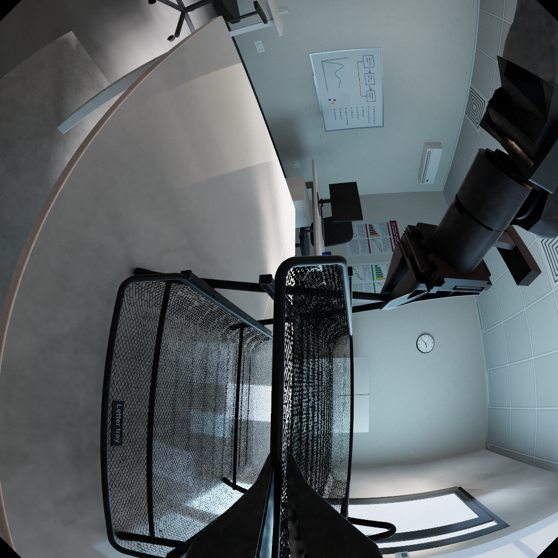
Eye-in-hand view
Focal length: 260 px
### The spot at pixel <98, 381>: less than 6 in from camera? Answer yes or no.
no

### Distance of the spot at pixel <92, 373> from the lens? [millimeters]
about 183 mm

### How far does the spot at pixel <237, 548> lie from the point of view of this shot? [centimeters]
about 4.6 cm

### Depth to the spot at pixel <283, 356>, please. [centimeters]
about 12.0 cm

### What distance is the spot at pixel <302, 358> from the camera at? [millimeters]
about 172 mm

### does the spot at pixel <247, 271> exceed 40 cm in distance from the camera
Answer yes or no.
yes

